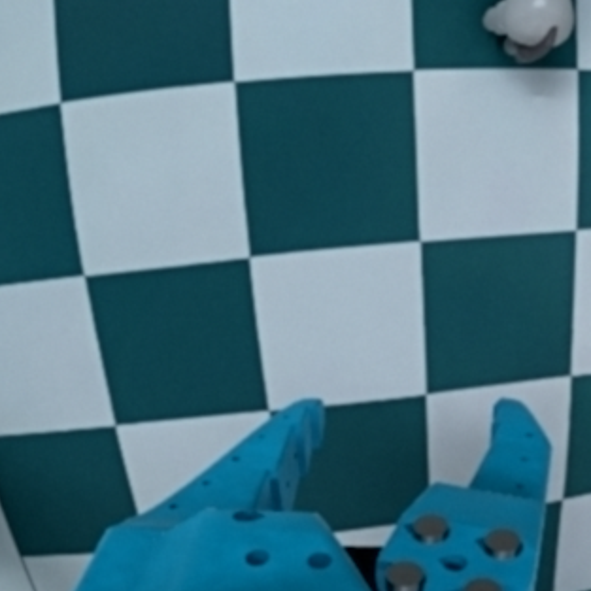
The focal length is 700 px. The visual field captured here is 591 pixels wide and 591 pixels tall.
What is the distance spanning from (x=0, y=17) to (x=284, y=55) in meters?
0.10

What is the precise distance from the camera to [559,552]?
10.82 inches

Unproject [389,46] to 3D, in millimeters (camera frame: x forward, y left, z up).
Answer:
(211, -28, 79)

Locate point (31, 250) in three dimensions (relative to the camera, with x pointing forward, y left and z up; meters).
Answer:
(0.228, 0.091, 0.016)

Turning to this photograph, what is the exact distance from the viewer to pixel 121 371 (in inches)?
9.52

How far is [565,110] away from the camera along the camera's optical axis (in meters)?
0.22

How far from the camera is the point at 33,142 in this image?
0.712 ft

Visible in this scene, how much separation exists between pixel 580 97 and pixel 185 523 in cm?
19.2

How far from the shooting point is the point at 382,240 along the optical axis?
23.1 cm

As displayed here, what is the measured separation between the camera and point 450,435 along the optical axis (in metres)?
0.25

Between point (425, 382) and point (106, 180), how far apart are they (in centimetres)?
13.1

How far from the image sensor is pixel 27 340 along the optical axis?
0.24 metres

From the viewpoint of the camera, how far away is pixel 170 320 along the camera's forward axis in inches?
9.32

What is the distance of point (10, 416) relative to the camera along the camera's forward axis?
24.6 centimetres

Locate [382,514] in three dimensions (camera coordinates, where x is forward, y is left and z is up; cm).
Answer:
(26.4, -3.3, -8.6)

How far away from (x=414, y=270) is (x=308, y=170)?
0.162 ft
